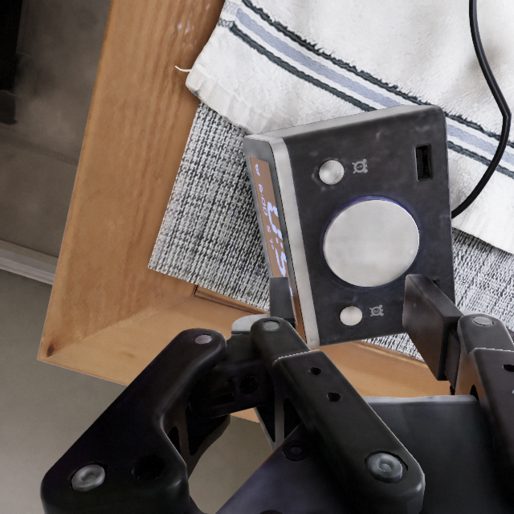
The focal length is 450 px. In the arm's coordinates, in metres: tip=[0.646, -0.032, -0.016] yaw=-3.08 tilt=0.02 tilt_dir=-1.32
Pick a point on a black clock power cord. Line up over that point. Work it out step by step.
Black clock power cord: pixel (499, 97)
Where the gripper would land: (335, 275)
Offset right in the picture ≈ 0.077 m
Offset up in the picture ≈ 0.071 m
Picture right, in the arm's axes = (cos(yaw), sin(yaw)) = (cos(-3.08), sin(-3.08)) = (-0.998, -0.062)
Picture up, in the arm's axes = (-sin(yaw), cos(yaw)) = (0.062, -0.998)
Move = offset right × picture right + offset up × picture up = 0.077 × (-0.998, -0.062) + 0.071 × (0.062, -0.998) = (-0.072, -0.076) m
Target = tip + move = (0.646, -0.032) + (-0.072, -0.076) = (0.574, -0.108) m
Length of the move = √((-0.072)² + (-0.076)²) = 0.105 m
Lined up already (within 0.02 m)? 0.105 ≥ 0.02, so no
